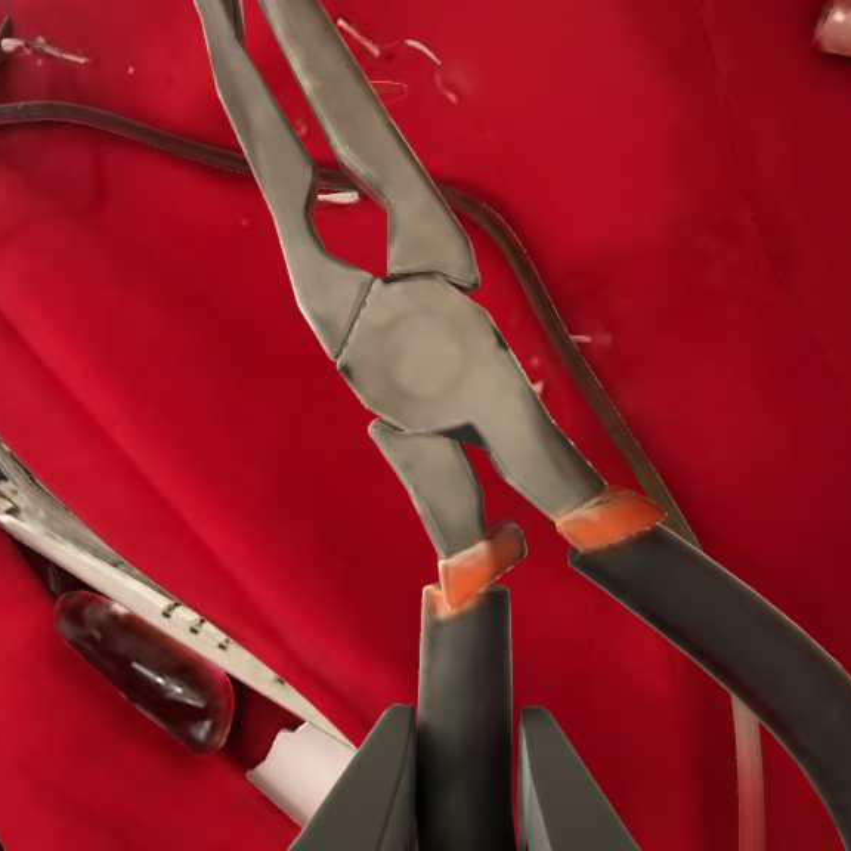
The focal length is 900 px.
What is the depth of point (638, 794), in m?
0.173
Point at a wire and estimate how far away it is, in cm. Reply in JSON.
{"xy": [464, 204], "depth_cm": 21.4}
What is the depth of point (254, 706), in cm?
22.4
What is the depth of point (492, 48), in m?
0.219
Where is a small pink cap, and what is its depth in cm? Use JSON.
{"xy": [847, 34], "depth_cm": 19.5}
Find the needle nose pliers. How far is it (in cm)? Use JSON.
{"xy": [802, 695], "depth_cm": 10.3}
